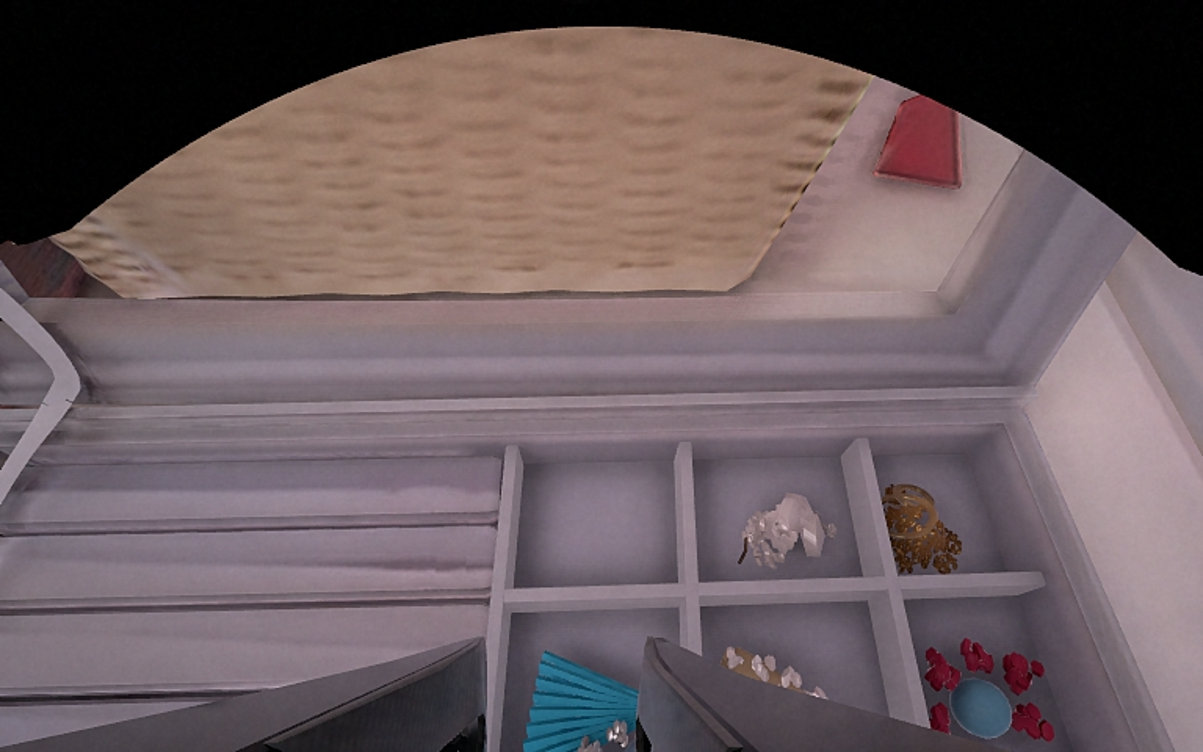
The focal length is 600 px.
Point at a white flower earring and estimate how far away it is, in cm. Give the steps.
Pixel: (793, 509)
Endpoints: (757, 565), (811, 508)
Size in the image = √((811 − 757)² + (565 − 508)²) = 79 px
True size ≈ 2.4 cm
Distance = focal length × true size ÷ size in the image = 600 × 2.4 ÷ 79 = 18.2 cm
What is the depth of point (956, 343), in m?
0.180
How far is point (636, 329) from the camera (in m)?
0.174
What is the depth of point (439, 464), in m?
0.185
